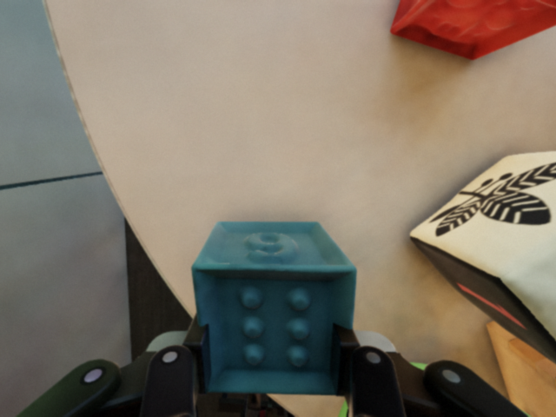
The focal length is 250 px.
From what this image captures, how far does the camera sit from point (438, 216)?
15.6 centimetres

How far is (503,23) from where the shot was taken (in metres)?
0.12

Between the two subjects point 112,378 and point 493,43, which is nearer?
point 112,378

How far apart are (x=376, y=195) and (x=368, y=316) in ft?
0.30

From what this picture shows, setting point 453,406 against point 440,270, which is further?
point 440,270

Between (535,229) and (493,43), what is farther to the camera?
(493,43)

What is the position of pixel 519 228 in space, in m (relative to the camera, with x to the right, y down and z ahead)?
(0.099, 0.008, 0.107)

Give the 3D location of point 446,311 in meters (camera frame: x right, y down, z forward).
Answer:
(0.124, 0.076, 0.191)

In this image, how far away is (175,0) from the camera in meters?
0.14

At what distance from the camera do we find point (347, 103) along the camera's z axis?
0.503 ft

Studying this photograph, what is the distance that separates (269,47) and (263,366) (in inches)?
6.31

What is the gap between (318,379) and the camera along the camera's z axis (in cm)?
9.8

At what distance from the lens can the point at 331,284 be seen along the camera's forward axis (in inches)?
3.49

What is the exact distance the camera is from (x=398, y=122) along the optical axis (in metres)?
0.16

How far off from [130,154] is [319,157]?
11.8cm

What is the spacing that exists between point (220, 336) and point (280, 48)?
15.1 centimetres

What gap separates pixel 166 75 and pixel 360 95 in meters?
0.12

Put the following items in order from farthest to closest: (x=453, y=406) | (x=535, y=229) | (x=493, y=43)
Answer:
(x=493, y=43), (x=535, y=229), (x=453, y=406)

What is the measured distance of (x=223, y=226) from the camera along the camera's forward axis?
13.1 centimetres

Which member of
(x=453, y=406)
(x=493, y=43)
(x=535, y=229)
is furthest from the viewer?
(x=493, y=43)

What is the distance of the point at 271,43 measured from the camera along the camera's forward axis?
144 millimetres

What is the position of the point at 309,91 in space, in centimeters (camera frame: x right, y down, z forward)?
(1.9, -7.0, 15.1)
